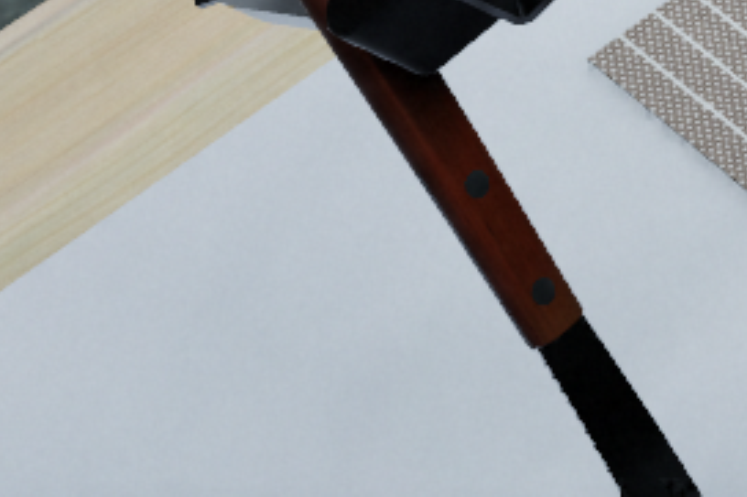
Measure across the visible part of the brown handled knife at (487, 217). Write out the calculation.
Real span: about 1.5 cm
Opposite edges: (456, 238), (516, 200)
Span in the image = sqrt((516 - 456)^2 + (238 - 200)^2) = 71 px
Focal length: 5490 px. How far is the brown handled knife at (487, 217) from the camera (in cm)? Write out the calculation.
Depth = focal length * real span / span in the image = 5490 * 1.5 / 71 = 116.0 cm
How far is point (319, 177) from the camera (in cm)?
147.8
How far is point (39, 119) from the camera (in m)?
1.524
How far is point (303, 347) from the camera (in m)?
1.438
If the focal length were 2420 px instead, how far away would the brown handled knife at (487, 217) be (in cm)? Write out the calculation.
Depth = focal length * real span / span in the image = 2420 * 1.5 / 71 = 51.1 cm
